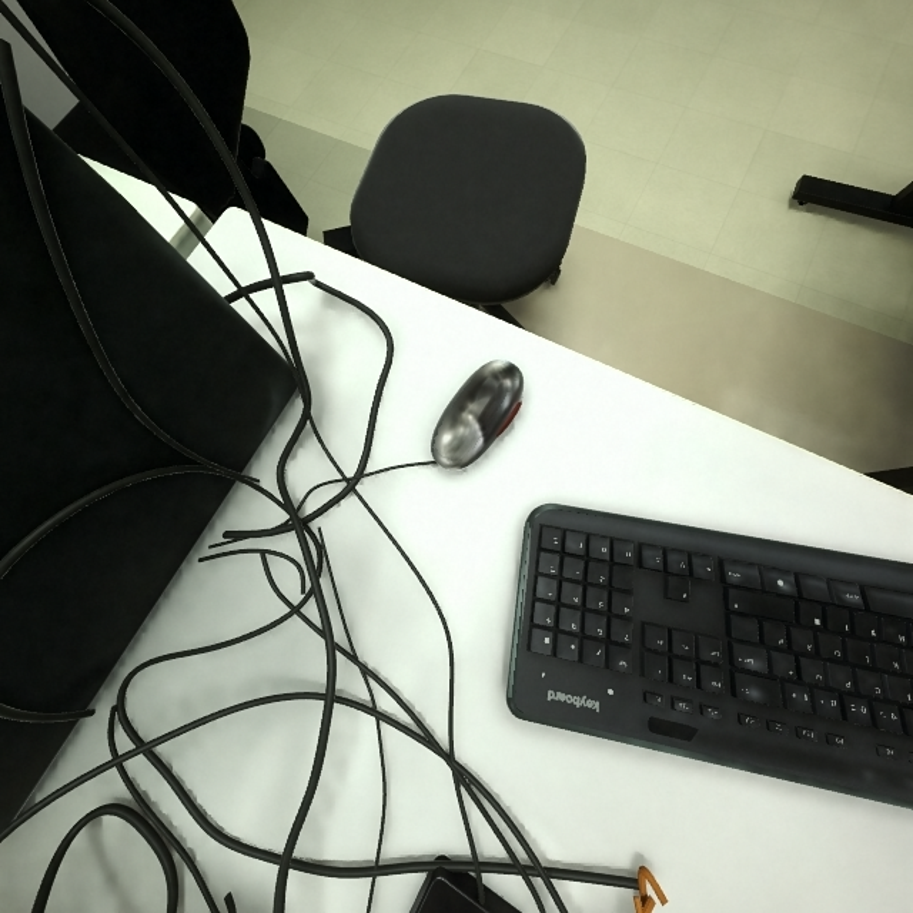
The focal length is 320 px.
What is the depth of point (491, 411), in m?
0.271
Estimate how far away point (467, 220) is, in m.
0.639
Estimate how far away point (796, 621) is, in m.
0.238
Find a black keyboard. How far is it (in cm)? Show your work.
Location: (676, 682)
Opposite edges: (702, 761), (740, 535)
Size in the image = sqrt((740 - 702)^2 + (761 - 535)^2) = 229 px
True size ≈ 16.2 cm
Distance = focal length * true size / size in the image = 320 * 16.2 / 229 = 22.6 cm
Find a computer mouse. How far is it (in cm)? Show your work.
Location: (461, 418)
Opposite edges: (439, 466), (515, 365)
Size in the image = sqrt((515 - 439)^2 + (466 - 365)^2) = 126 px
True size ≈ 11.2 cm
Distance = focal length * true size / size in the image = 320 * 11.2 / 126 = 28.4 cm
